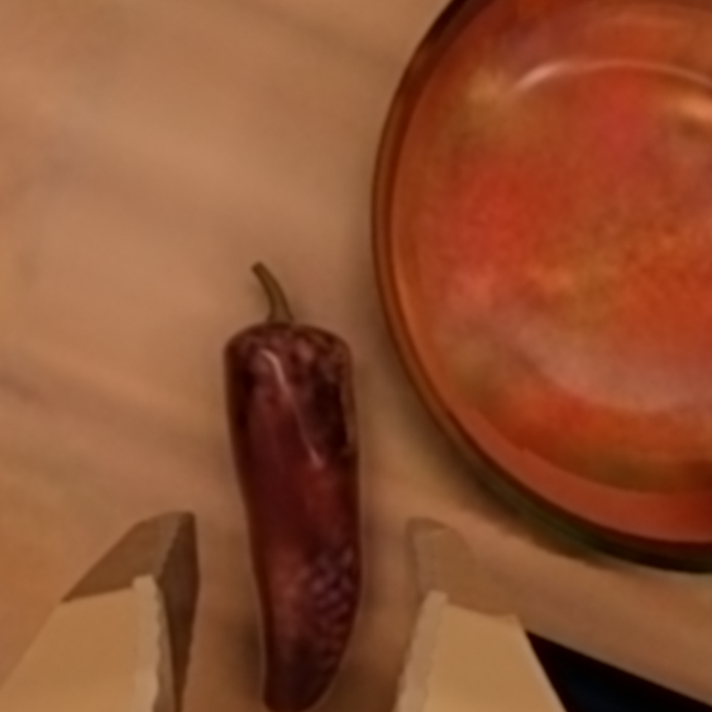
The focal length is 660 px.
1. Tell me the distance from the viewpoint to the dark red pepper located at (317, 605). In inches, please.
Depth: 8.0 in.
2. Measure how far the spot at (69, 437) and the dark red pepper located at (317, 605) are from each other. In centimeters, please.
Estimated: 10.4 cm.
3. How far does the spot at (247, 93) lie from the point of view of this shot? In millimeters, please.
Its depth is about 239 mm.
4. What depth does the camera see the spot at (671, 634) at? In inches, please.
I'd say 9.7 in.
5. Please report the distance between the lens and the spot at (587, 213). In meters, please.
It's about 0.241 m away.
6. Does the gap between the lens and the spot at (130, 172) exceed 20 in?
no
